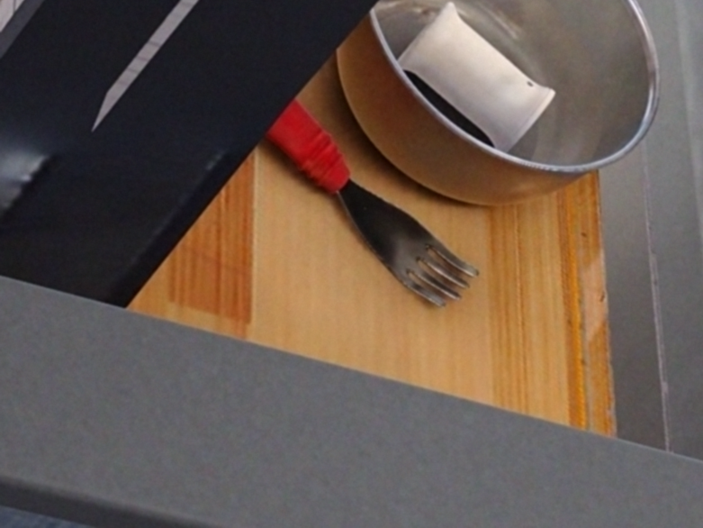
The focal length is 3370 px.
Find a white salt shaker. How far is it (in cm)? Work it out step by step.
Position in the image: (515, 96)
Endpoints: (421, 31), (531, 125)
Size in pixels = √((531 − 421)² + (125 − 31)²) = 145 px
Actual size ≈ 5.1 cm
Distance = focal length × actual size ÷ size in pixels = 3370 × 5.1 ÷ 145 = 118.5 cm
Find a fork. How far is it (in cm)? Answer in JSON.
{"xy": [380, 223], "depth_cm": 116.6}
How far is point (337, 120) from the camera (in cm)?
118.5
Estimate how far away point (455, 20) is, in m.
1.199
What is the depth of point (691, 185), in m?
1.583
